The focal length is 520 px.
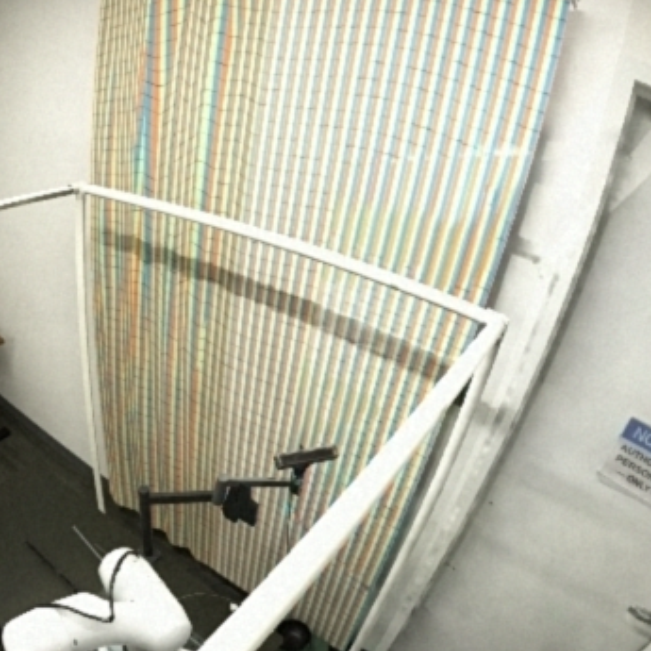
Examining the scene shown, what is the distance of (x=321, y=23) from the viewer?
3.964ft

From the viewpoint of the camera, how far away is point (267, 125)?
138.4 cm

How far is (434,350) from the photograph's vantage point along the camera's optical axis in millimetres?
1341

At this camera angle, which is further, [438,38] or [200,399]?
[200,399]

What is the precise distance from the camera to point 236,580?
2.158 metres

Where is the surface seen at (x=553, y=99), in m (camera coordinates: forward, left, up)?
(1.081, -0.532, 0.554)

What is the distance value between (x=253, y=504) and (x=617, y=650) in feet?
4.978

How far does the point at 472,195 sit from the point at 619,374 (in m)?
0.647

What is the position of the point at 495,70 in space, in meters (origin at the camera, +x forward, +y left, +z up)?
(1.051, -0.381, 0.589)

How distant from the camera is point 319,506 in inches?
68.06

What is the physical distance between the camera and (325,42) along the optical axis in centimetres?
122.2

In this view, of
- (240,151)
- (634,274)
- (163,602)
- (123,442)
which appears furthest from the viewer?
(123,442)

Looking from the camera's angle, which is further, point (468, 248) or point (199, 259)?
point (199, 259)

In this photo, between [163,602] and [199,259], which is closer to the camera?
[163,602]

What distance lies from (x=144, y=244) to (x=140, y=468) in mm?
1074

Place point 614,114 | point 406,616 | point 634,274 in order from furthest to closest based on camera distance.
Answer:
point 406,616 → point 634,274 → point 614,114

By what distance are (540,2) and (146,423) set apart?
2045mm

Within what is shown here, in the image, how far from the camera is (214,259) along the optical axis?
63.92 inches

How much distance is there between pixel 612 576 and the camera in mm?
1435

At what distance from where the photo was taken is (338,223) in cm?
137.4

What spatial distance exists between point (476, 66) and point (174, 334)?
4.376 ft

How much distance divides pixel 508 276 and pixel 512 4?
0.671m

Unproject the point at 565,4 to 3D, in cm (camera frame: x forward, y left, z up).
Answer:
(91.9, -51.7, 72.5)
